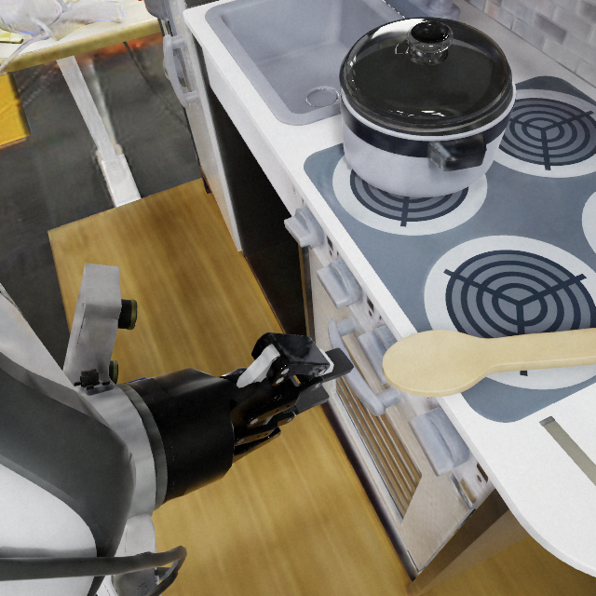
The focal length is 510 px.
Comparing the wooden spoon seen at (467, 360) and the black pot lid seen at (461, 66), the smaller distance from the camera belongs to the wooden spoon.
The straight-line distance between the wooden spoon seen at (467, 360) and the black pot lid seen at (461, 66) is 20.3 cm.
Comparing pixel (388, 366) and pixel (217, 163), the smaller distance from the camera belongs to pixel (388, 366).
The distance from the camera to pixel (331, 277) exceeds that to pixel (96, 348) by 10.7 cm.
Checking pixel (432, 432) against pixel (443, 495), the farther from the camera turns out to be pixel (443, 495).
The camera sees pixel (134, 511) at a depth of 25.9 cm.
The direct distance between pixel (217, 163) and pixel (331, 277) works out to 44.6 cm.
